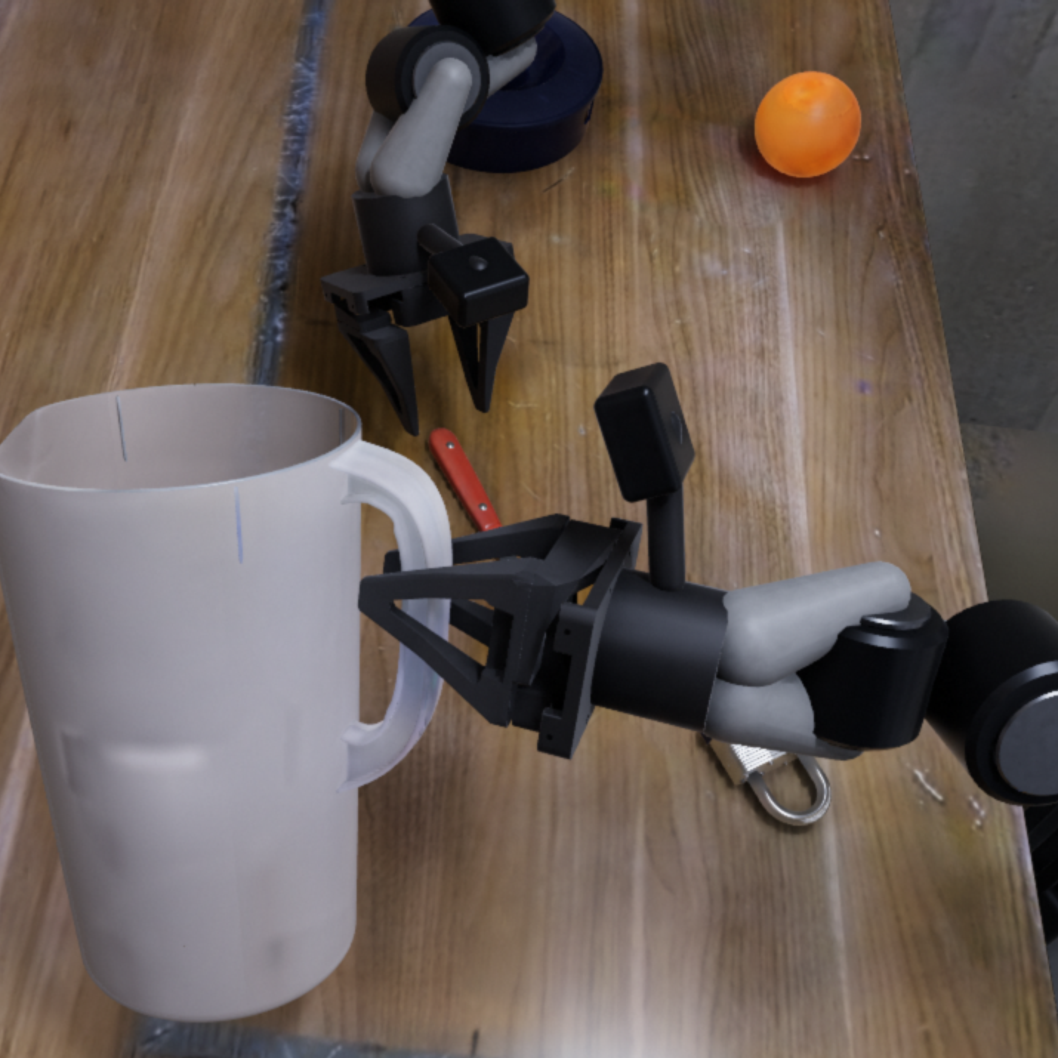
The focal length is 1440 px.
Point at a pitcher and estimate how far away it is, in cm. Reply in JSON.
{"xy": [216, 493], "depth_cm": 54.7}
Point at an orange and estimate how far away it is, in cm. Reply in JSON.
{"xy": [805, 127], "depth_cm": 104.4}
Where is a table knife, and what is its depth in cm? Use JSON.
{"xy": [480, 509], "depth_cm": 90.2}
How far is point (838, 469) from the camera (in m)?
0.94
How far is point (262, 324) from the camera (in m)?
0.99
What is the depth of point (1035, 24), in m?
1.59
